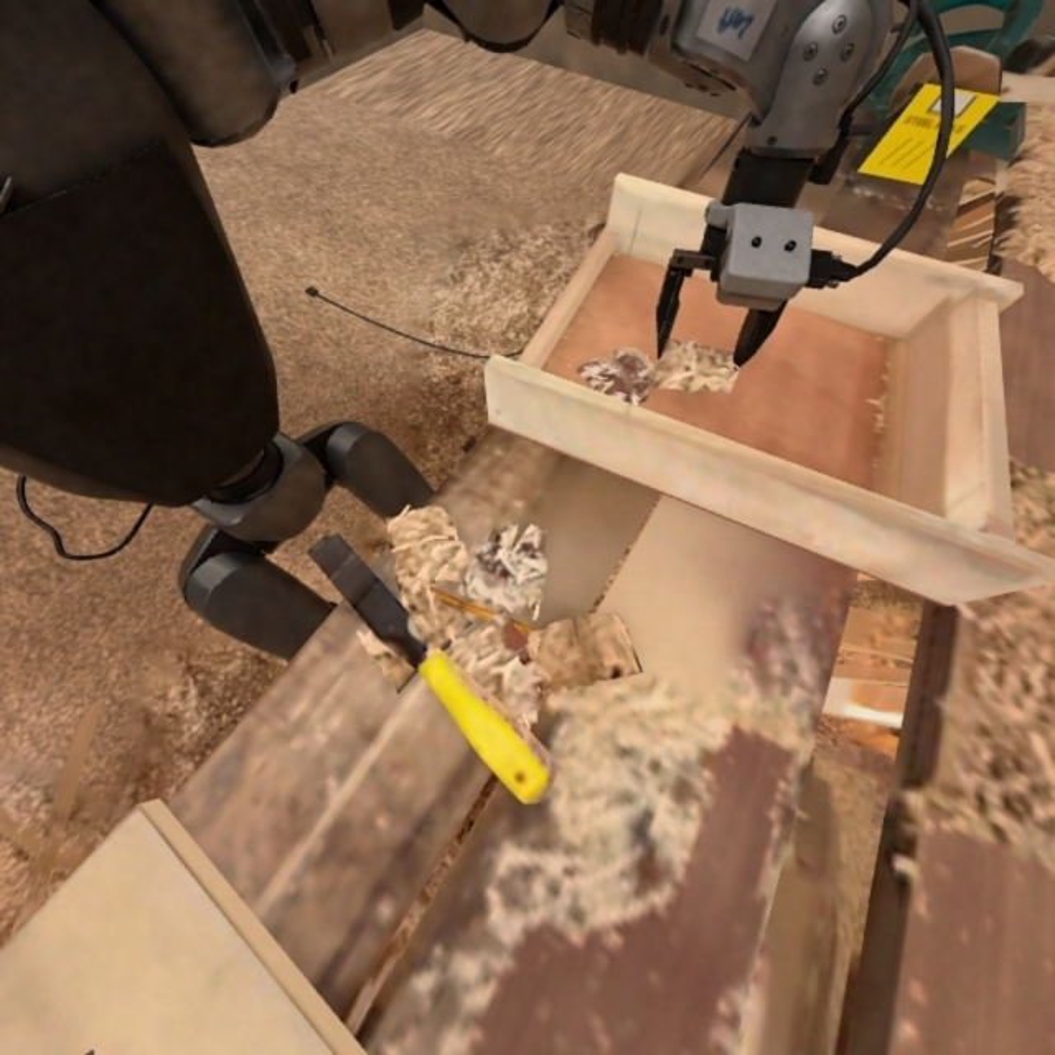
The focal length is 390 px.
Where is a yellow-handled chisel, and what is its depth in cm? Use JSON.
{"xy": [523, 768], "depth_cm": 25.4}
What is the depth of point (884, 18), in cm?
19.8
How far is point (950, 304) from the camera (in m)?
0.43
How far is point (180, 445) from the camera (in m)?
0.30
